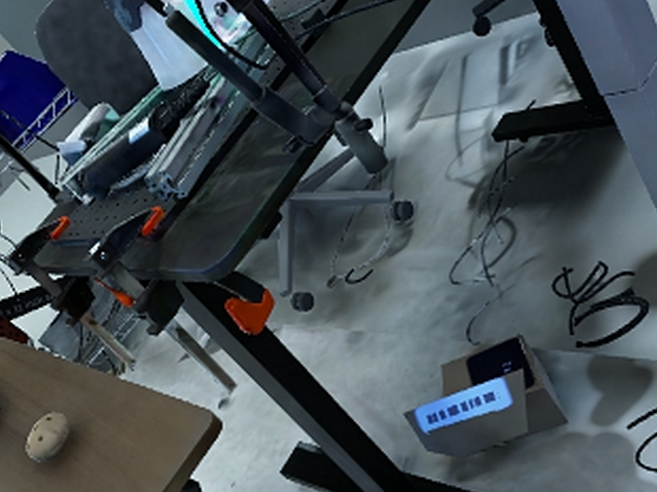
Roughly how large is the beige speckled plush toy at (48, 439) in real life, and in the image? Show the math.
Actual span ≈ 5.0 cm
Endpoints: (48, 414), (48, 461)
Span in the image = 461 − 414 = 47 px
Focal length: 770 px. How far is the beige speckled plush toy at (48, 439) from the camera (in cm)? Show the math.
Distance from the camera = focal length × actual span ÷ span in the image = 770 × 5.0 ÷ 47 = 81.9 cm
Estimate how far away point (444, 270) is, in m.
1.81
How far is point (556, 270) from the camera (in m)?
1.58
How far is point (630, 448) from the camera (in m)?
1.22
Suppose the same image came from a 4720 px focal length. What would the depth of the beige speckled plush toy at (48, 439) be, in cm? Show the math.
Distance from the camera = focal length × actual span ÷ span in the image = 4720 × 5.0 ÷ 47 = 502.1 cm
